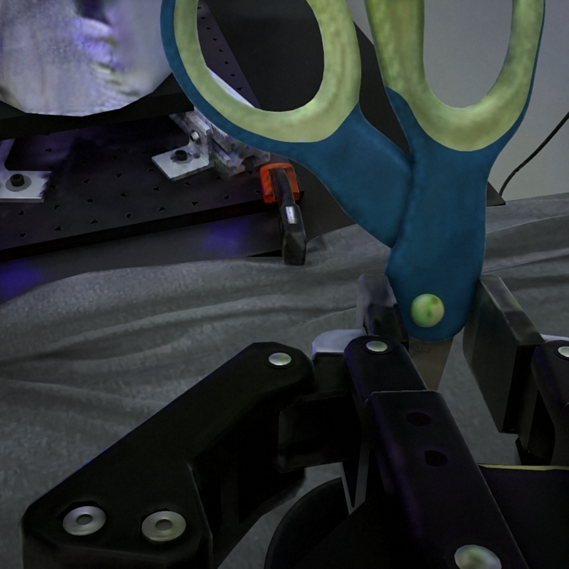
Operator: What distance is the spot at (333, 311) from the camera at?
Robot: 45.7 centimeters
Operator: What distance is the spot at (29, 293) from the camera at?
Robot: 44.7 centimeters
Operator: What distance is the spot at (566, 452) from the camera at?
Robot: 10.3 centimeters
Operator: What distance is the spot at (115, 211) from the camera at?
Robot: 50.6 centimeters
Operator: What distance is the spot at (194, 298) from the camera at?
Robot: 44.2 centimeters
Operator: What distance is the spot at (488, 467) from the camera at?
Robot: 9.8 centimeters
